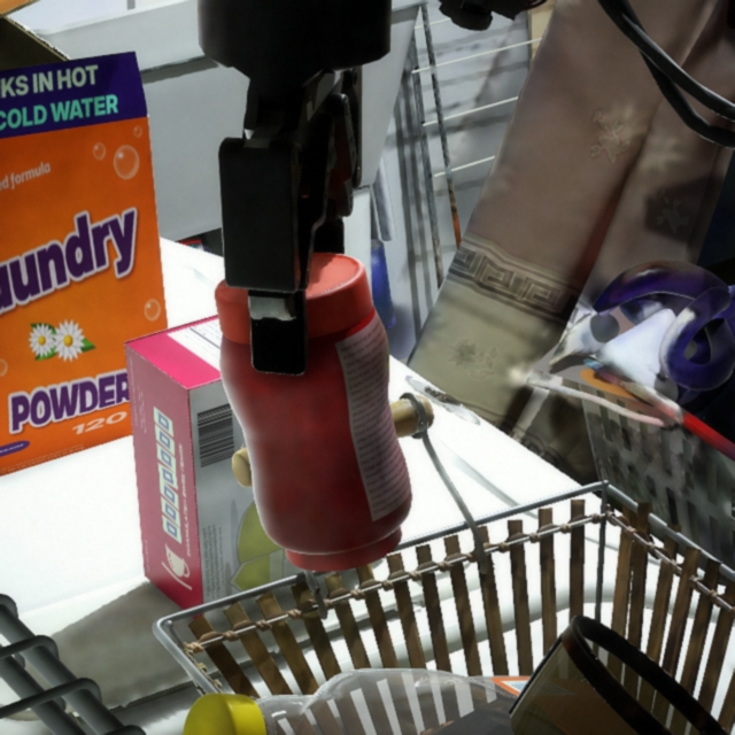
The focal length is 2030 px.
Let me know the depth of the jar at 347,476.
roughly 2.7 feet
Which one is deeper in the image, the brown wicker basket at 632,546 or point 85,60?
point 85,60
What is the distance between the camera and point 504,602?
roughly 3.7 feet
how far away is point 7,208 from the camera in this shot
roughly 4.0 feet
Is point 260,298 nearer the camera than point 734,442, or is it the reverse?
point 260,298
